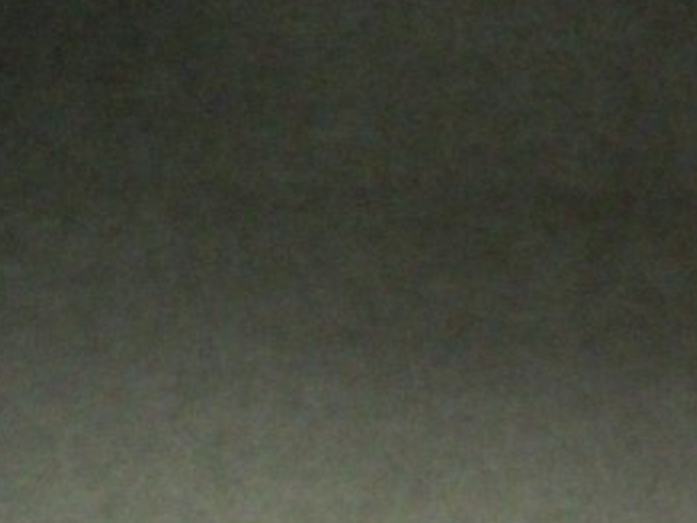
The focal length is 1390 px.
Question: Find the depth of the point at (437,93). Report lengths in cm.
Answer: 76.3cm

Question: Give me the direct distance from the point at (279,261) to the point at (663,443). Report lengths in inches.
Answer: 8.2in

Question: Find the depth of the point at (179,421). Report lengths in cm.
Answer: 65.9cm

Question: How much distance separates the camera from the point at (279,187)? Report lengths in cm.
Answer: 73.1cm

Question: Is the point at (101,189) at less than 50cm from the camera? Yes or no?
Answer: No

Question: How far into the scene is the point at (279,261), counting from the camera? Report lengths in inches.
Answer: 27.8in

